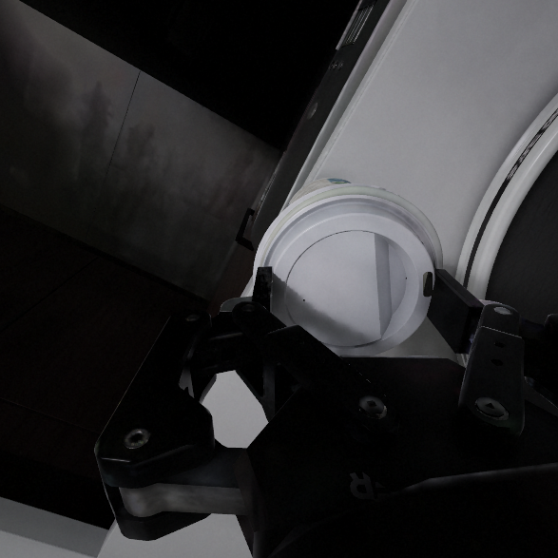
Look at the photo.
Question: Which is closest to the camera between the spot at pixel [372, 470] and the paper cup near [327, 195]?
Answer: Pretty sure it's the spot at pixel [372, 470].

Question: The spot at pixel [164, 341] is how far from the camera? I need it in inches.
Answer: It's roughly 4.0 in from the lens.

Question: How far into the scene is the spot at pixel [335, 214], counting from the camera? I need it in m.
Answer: 0.143 m, roughly.

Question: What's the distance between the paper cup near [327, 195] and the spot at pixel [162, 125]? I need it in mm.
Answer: Just about 1063 mm.

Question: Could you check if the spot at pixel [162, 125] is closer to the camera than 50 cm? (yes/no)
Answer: no

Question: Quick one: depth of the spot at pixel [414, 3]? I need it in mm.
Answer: It's roughly 223 mm from the lens.

